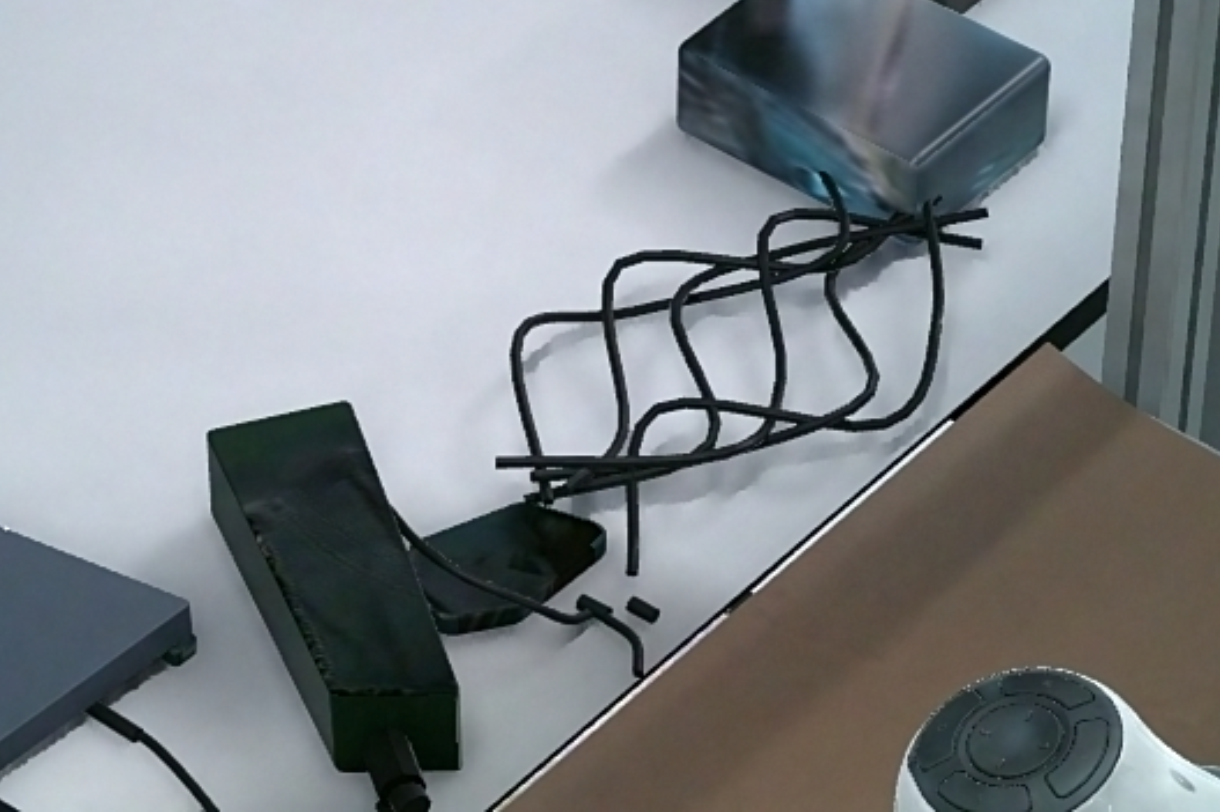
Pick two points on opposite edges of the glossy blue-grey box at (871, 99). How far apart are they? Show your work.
Real span ~ 17.6 cm
Opposite edges: (709, 20), (1013, 168)
Apparent span = sqrt((1013 - 709)**2 + (168 - 20)**2) = 338 px
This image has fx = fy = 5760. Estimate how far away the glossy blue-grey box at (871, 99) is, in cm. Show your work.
Depth = focal length * real span / apparent span = 5760 * 17.6 / 338 = 299.9 cm
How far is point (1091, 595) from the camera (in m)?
2.76
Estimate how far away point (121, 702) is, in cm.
270.8
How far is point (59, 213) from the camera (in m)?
2.98
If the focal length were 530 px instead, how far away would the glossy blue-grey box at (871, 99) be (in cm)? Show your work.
Depth = focal length * real span / apparent span = 530 * 17.6 / 338 = 27.6 cm
